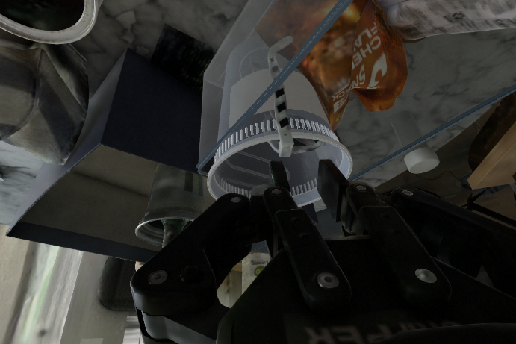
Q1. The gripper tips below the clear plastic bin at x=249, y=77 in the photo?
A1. yes

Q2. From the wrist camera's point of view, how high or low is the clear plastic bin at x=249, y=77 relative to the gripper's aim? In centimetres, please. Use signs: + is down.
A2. -5.1

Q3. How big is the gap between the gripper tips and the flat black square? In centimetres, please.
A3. 19.7

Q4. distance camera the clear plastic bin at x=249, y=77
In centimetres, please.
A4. 20.3

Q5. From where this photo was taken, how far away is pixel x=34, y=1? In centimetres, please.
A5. 21.5

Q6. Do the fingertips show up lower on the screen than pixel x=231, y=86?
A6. yes

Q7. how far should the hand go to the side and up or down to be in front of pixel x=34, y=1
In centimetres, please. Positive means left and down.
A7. (19.3, -10.5)

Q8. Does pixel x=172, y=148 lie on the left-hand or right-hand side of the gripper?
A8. left

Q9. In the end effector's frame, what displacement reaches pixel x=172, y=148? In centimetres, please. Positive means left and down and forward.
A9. (9.9, 1.4, 9.2)

